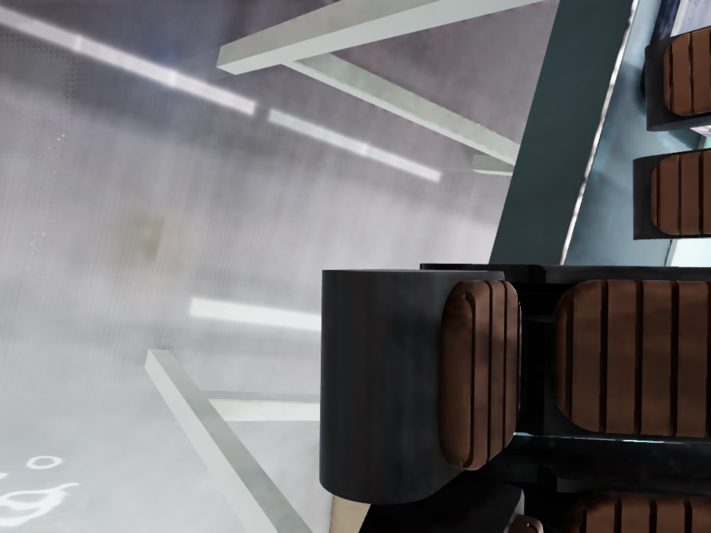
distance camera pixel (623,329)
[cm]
6.1 centimetres from the camera.
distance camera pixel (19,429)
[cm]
73.3 centimetres from the camera.
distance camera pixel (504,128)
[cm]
111.5 centimetres from the camera.
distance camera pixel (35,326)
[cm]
71.8 centimetres from the camera.
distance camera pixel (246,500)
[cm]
48.7 centimetres from the camera.
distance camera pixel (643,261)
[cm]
16.2 centimetres from the camera.
